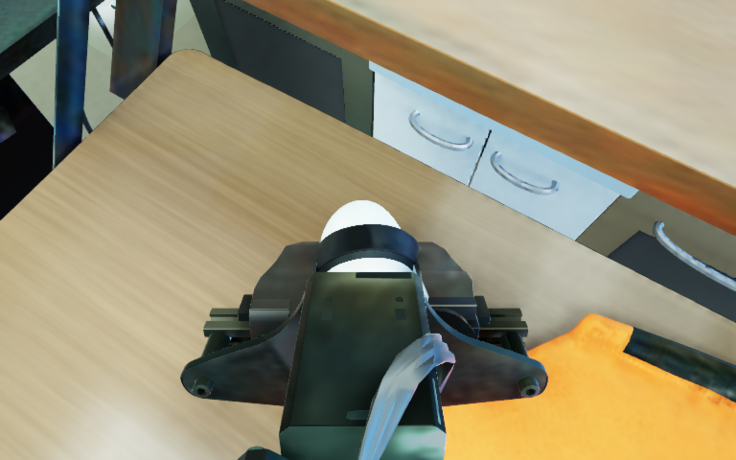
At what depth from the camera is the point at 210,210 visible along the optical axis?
24.3 centimetres

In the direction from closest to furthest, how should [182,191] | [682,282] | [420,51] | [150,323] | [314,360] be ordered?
[314,360]
[420,51]
[150,323]
[182,191]
[682,282]

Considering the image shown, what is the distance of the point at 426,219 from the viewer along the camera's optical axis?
0.792ft

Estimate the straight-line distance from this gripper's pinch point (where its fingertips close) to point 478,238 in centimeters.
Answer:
6.8

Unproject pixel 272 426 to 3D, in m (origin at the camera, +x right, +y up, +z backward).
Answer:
(-0.039, -0.080, -0.204)

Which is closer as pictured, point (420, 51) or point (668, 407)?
point (420, 51)

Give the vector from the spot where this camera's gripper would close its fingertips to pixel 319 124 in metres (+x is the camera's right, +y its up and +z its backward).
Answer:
(-0.025, 0.067, -0.067)

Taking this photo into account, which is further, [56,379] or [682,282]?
[682,282]

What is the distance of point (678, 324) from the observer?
0.22 metres

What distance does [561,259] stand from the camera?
234 millimetres

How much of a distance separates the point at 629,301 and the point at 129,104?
268 mm

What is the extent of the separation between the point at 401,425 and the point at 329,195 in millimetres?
171

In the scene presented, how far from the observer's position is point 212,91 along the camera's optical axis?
27.2 centimetres

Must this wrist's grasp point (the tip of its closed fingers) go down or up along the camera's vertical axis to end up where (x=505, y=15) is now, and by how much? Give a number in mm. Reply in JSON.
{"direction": "up", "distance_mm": 65}

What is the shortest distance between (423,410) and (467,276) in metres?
0.08

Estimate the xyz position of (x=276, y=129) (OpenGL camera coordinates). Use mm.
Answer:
(-48, 52, -262)

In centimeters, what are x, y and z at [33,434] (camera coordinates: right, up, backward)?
(-13.5, -8.2, -20.2)

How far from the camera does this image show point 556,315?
0.22 m

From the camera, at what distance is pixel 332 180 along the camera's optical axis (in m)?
0.25

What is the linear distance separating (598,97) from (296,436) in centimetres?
9.7

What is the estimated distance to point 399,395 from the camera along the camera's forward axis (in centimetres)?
8.3

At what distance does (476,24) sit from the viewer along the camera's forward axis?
12.4 cm

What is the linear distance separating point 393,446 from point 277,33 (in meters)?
0.73

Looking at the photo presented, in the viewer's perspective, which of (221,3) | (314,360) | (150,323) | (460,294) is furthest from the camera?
(221,3)

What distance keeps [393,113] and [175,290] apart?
0.55m

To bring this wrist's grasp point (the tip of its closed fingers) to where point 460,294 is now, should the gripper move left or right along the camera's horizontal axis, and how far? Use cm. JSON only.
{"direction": "right", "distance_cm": 2.8}
